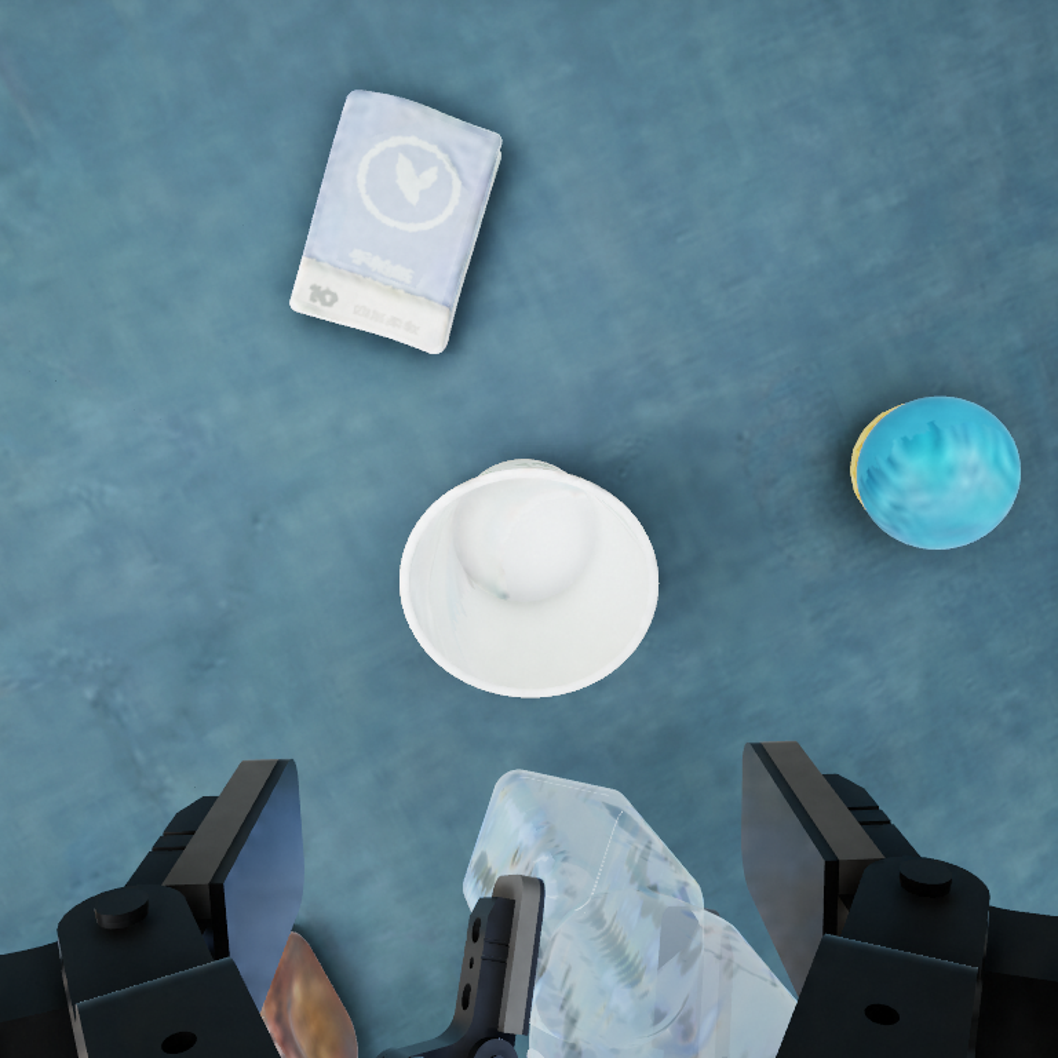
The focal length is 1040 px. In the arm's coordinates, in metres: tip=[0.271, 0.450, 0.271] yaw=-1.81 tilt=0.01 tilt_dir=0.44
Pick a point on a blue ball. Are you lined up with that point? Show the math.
Blue ball: at (929, 484)
Spot straight below the gripper: (514, 531)
Offset right in the image ≈ 0.131 m
Offset up in the image ≈ 0.020 m
Image right, in the arm's axes = (cos(yaw), sin(yaw)) = (cos(-1.81), sin(-1.81)) = (-0.237, -0.972)
Image up, in the arm's axes = (-sin(yaw), cos(yaw)) = (0.972, -0.237)
Move = offset right × image right + offset up × image up = 0.131 × (-0.237, -0.972) + 0.020 × (0.972, -0.237) = (-0.012, -0.132) m
Target = tip + move = (0.271, 0.450) + (-0.012, -0.132) = (0.259, 0.318) m
Length of the move = √((-0.012)² + (-0.132)²) = 0.133 m
Lined up (within 0.02 m)? 0.133 ≥ 0.02, so no
